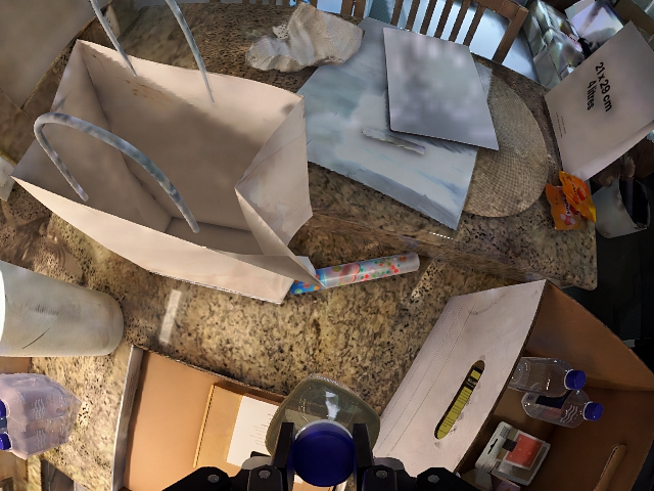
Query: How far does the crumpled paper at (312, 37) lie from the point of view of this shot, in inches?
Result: About 19.0 in
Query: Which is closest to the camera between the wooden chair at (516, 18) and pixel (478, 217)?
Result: Pixel (478, 217)
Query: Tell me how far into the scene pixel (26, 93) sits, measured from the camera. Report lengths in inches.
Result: About 14.0 in
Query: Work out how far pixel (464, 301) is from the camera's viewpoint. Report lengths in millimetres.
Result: About 454 mm
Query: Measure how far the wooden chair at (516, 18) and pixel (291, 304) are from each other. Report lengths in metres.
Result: About 0.925 m
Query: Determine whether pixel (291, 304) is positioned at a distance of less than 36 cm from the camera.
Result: No
